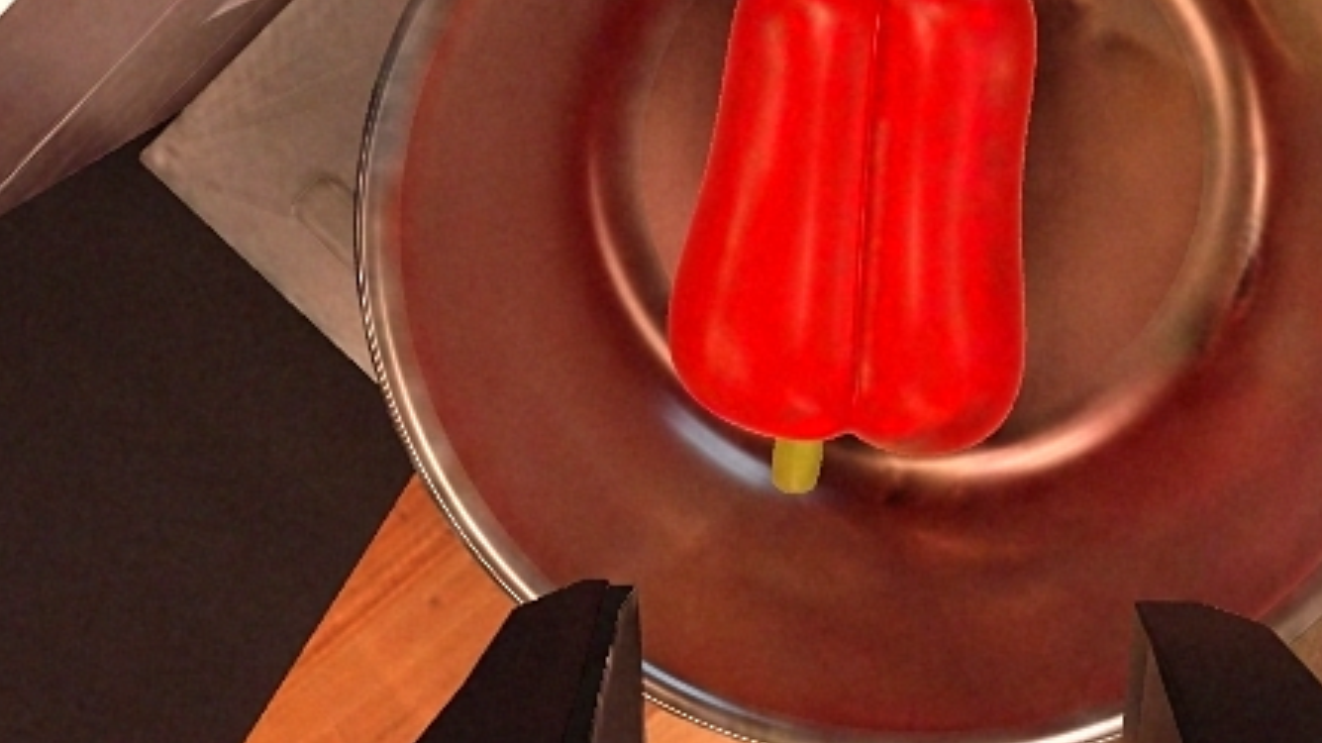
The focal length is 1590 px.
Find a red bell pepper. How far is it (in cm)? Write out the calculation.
Location: (868, 129)
Endpoints: (695, 208), (1021, 221)
Size in pixels = √((1021 - 695)² + (221 - 208)²) = 326 px
Real size ≈ 3.7 cm
Distance = focal length × real size / size in pixels = 1590 × 3.7 / 326 = 18.0 cm
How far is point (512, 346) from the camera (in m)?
0.195
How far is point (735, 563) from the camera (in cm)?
20.9
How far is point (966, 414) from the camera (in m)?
0.178
